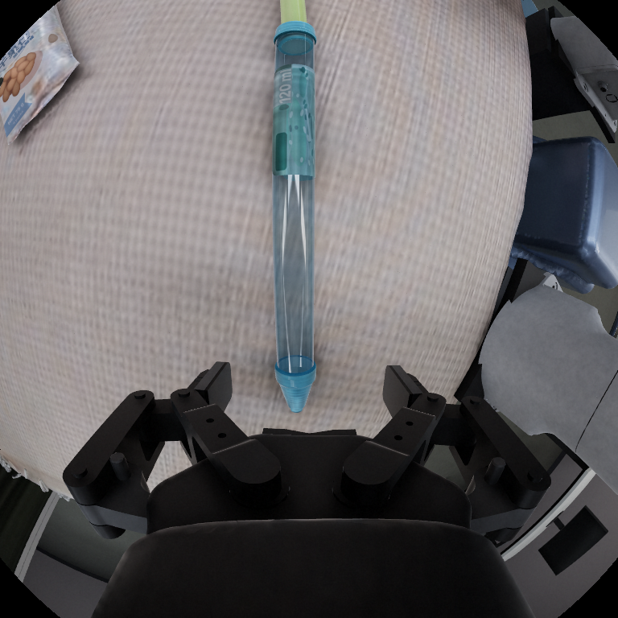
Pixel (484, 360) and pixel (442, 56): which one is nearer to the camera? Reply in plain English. For pixel (484, 360) versus pixel (442, 56), closer to the camera is pixel (442, 56).
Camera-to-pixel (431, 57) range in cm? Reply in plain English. From the lens, pixel (431, 57) is about 15.4 cm away.
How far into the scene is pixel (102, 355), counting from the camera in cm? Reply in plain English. In this image, the depth of pixel (102, 355) is roughly 19.7 cm.
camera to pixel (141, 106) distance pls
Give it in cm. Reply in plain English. The z-distance from the camera to pixel (141, 106) is 14.0 cm.
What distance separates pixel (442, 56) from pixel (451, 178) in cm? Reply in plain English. The direct distance between pixel (442, 56) and pixel (451, 178) works out to 12.8 cm.
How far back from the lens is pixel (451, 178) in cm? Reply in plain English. The estimated depth of pixel (451, 178) from the camera is 19.4 cm.
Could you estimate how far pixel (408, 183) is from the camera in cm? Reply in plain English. From the viewpoint of this photo, pixel (408, 183) is 19.1 cm away.
